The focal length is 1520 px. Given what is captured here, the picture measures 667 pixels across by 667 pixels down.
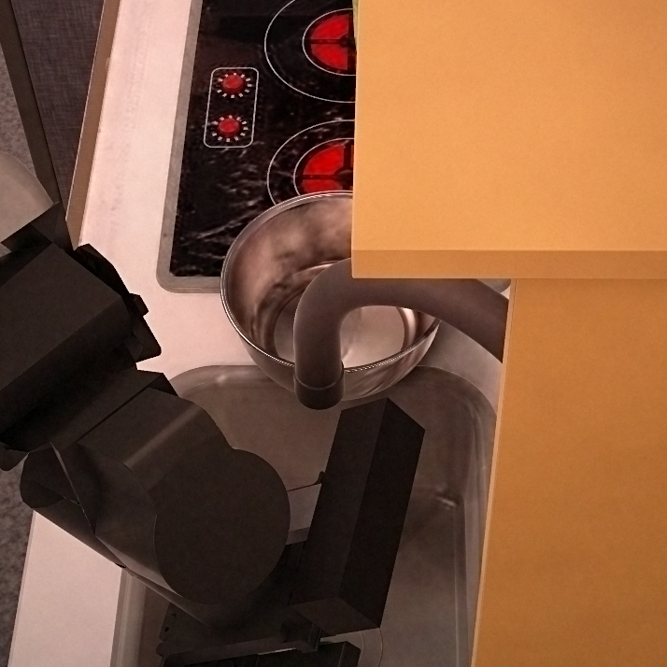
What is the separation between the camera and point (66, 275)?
57.3 centimetres

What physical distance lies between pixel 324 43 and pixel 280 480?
45.5 centimetres

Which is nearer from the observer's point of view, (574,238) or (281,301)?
(574,238)

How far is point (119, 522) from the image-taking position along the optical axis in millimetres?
554

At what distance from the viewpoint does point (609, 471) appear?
36.9cm

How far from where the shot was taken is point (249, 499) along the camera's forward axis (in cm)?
55.0

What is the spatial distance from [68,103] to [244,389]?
574 millimetres

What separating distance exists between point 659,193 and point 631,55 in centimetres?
3.9

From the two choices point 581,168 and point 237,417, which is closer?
point 581,168

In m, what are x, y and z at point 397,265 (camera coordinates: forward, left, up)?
(0.291, -0.012, 0.013)

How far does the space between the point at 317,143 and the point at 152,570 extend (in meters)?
0.410

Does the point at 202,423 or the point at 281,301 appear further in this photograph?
the point at 281,301

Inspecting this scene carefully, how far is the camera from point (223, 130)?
2.950 feet

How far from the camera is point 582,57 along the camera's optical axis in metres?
0.317

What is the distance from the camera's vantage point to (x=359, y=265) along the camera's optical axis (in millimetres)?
291

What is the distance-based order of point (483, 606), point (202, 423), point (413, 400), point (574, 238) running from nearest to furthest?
point (574, 238) → point (483, 606) → point (202, 423) → point (413, 400)

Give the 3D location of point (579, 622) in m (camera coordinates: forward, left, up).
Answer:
(0.434, -0.070, -0.082)

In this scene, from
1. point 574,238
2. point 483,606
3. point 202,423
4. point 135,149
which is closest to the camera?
point 574,238

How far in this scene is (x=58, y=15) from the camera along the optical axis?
1215 mm

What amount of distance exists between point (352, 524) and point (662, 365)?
0.262m

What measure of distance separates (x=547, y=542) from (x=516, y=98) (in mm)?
136

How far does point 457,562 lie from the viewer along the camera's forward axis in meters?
0.802

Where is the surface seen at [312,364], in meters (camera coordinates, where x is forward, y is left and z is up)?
(0.673, 0.009, -0.014)
